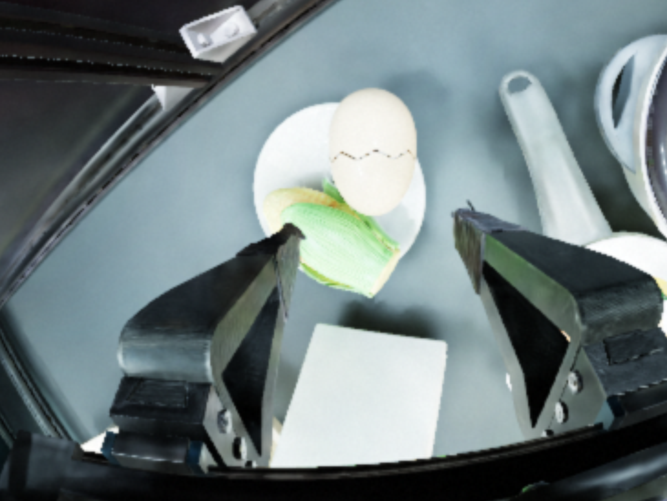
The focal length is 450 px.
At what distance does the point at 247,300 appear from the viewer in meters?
0.100

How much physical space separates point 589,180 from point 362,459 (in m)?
0.182

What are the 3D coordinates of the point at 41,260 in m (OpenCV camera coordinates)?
(-0.276, 0.019, 0.366)

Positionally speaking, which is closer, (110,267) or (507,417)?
(507,417)

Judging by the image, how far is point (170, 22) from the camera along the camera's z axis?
0.195 m

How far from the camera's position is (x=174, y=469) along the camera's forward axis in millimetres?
68

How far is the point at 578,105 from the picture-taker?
20.0cm

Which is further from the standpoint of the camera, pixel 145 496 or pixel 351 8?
pixel 351 8

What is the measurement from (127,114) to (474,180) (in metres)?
0.228

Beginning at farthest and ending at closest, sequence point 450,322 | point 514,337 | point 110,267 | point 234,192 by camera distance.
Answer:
point 110,267 → point 234,192 → point 450,322 → point 514,337

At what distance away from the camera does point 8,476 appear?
0.203 ft

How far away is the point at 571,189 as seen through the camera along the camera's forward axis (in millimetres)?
184

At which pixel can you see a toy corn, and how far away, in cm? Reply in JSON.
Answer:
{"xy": [346, 255], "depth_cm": 21.4}

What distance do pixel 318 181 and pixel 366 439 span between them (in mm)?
141

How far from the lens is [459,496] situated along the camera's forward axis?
5.9cm

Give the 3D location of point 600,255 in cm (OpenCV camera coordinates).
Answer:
(6.0, 0.3, 9.0)

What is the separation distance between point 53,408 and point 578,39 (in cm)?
59.9

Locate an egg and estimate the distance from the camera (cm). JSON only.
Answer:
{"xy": [360, 181], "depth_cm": 19.4}

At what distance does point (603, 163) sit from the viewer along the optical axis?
204 mm
